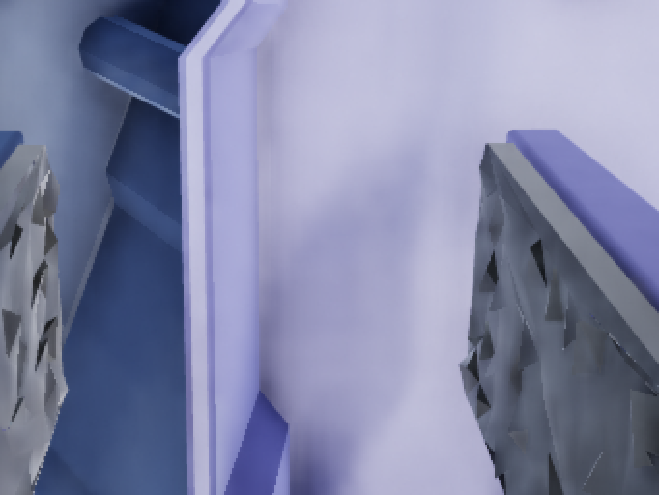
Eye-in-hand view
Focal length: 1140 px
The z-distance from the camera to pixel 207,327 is 0.087 m.
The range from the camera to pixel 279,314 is 0.117 m.
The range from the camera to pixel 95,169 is 0.142 m.
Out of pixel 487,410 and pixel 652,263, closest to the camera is pixel 652,263.
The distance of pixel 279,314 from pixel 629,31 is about 0.044 m.
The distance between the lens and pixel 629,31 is 0.113 m.
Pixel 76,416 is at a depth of 0.145 m.
